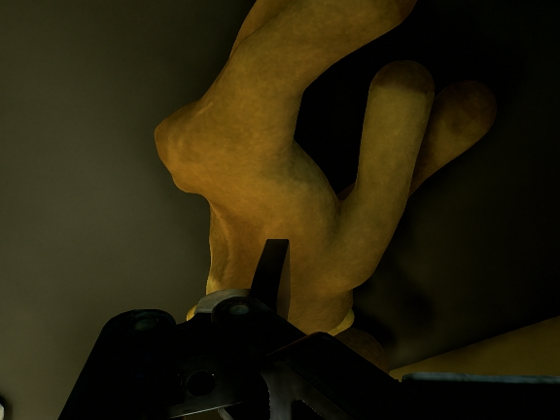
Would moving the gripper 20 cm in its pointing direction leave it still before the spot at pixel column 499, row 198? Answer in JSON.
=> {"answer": false}
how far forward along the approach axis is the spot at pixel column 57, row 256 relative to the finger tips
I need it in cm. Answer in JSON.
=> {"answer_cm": 11.0}
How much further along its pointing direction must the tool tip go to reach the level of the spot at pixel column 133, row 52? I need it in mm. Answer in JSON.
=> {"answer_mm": 89}
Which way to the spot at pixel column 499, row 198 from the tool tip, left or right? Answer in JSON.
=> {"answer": "right"}
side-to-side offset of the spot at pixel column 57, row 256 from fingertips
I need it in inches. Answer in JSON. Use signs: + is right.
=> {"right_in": -7.2}
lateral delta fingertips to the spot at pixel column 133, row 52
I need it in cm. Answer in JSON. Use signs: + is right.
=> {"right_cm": -11.8}
